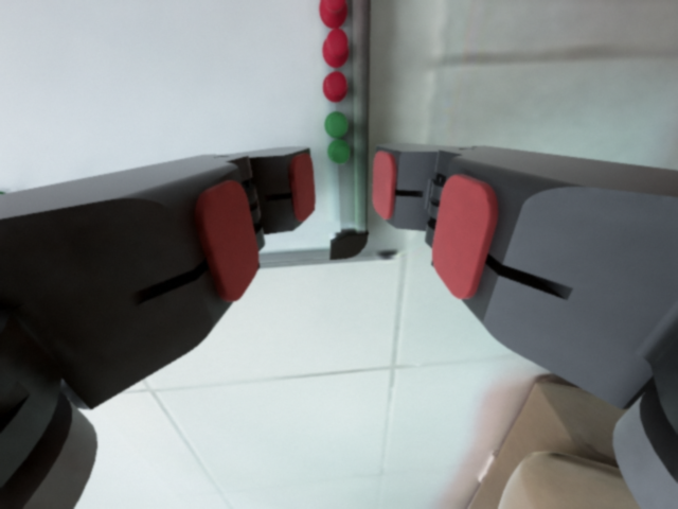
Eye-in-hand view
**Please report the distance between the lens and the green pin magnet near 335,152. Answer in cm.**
Around 14.9cm.

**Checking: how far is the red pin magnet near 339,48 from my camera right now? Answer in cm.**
Around 12.5cm.

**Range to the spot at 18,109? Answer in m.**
Around 0.147m.

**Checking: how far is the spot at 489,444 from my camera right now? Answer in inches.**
Around 17.0in.

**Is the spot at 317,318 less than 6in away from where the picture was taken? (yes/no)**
No.

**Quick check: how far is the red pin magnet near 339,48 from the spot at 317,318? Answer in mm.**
Around 229mm.

